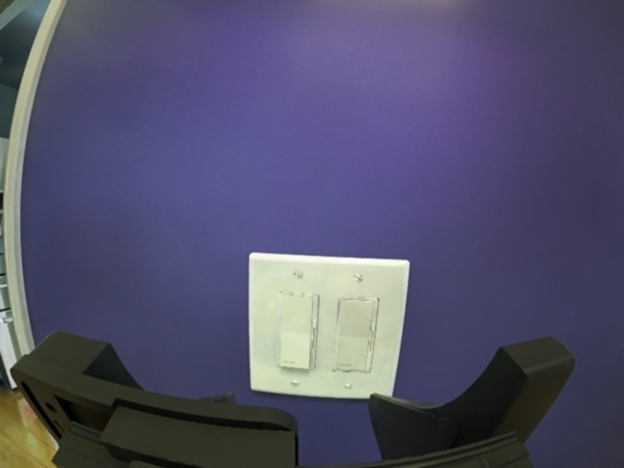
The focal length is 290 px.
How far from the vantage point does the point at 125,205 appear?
0.242 meters

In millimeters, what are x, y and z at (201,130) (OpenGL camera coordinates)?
(-96, 89, -232)

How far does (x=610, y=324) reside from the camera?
7.93 inches

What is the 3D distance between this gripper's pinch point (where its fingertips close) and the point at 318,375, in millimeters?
89

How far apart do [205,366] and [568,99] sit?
44.7cm

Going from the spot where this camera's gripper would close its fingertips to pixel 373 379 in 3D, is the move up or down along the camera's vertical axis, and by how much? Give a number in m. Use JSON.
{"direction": "down", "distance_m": 0.030}

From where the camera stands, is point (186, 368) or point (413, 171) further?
point (186, 368)

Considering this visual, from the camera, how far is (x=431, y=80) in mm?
212

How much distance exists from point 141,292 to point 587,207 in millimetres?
447

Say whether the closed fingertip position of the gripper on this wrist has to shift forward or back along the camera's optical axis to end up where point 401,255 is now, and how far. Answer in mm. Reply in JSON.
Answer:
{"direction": "forward", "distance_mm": 79}

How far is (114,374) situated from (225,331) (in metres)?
0.201

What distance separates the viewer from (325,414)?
0.235 m

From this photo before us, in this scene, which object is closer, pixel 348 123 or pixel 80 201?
pixel 348 123

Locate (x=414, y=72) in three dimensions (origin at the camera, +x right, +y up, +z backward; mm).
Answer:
(87, 136, -212)

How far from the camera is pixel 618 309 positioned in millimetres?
200

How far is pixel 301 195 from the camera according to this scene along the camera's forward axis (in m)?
0.227

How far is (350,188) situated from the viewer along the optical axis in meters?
0.223

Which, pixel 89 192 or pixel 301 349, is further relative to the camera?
pixel 89 192

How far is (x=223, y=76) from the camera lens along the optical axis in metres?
0.227

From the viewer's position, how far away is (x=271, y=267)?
0.225m

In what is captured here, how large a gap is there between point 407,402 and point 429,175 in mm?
171

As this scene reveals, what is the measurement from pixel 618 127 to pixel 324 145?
348mm

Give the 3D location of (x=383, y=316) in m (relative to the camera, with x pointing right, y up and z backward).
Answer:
(0.056, -0.065, -0.220)

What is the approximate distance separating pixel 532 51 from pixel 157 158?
384mm

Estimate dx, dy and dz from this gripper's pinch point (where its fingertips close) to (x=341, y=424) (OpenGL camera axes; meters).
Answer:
(0.033, -0.086, -0.091)
